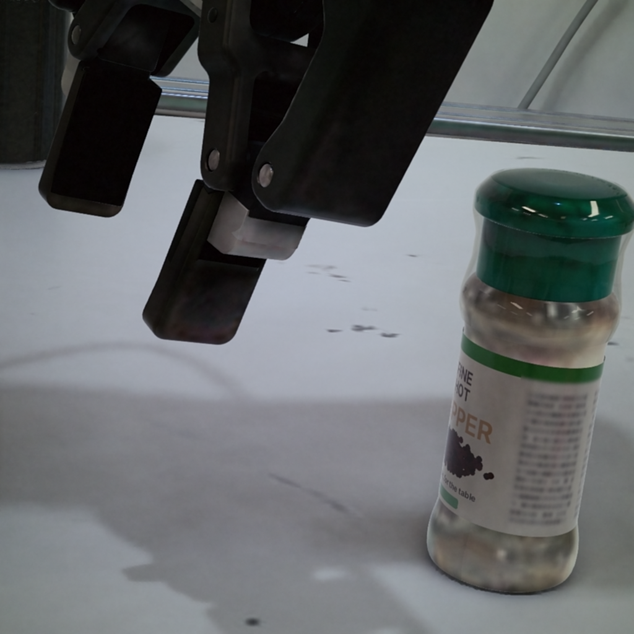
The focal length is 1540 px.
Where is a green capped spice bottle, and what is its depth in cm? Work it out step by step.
Location: (492, 506)
Edge pixels: (444, 450), (585, 471)
Size in pixels = √((585 - 444)² + (471 - 450)²) = 143 px
Real size ≈ 3.5 cm
Depth = focal length · real size / size in pixels = 1540 · 3.5 / 143 = 37.7 cm
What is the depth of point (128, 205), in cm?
70.2
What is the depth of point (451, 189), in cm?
79.1
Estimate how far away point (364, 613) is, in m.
0.366
